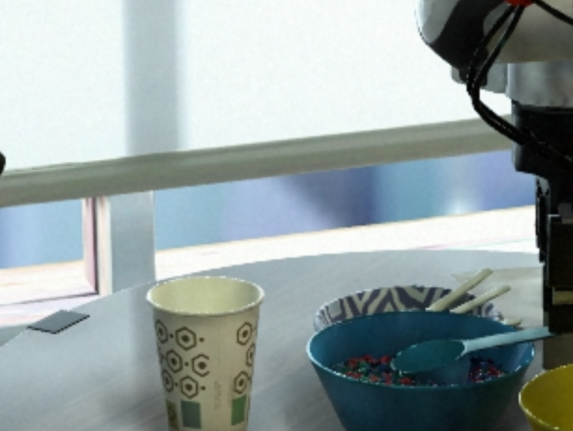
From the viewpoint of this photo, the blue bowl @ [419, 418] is 2.50 meters away.
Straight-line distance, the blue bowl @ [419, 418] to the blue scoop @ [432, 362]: 0.12 meters.
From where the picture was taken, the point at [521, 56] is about 2.37 meters away.
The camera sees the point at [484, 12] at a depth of 2.31 meters.
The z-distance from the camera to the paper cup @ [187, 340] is 2.51 meters.
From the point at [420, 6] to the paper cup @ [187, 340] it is 0.32 meters.
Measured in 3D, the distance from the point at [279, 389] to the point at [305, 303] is 0.21 meters.
